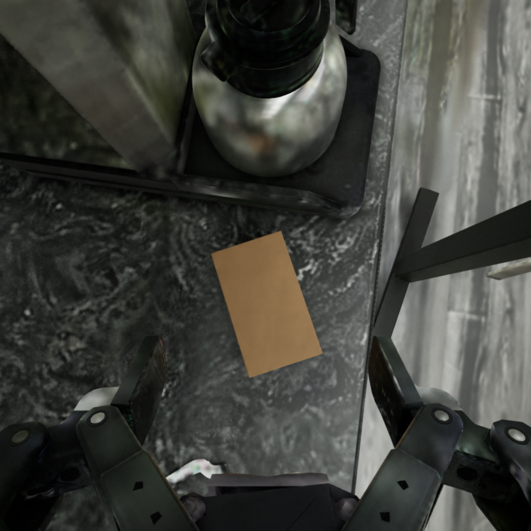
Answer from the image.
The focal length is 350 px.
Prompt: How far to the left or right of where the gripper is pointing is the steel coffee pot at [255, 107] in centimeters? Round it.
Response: Left 1 cm

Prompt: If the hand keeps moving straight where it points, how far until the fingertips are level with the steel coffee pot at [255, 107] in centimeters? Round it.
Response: 22 cm

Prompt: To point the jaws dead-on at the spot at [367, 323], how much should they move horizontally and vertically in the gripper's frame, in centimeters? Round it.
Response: Right 12 cm, down 14 cm

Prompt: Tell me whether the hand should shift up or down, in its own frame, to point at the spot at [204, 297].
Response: Down

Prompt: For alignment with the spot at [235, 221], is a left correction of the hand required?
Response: Yes

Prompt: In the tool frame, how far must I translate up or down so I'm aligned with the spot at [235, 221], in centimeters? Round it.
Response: Down 4 cm

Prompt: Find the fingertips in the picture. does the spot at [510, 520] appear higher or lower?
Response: Lower

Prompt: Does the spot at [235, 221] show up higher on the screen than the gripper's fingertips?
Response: Yes

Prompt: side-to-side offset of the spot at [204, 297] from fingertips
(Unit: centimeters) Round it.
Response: Left 8 cm

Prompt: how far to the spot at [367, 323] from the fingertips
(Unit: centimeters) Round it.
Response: 29 cm

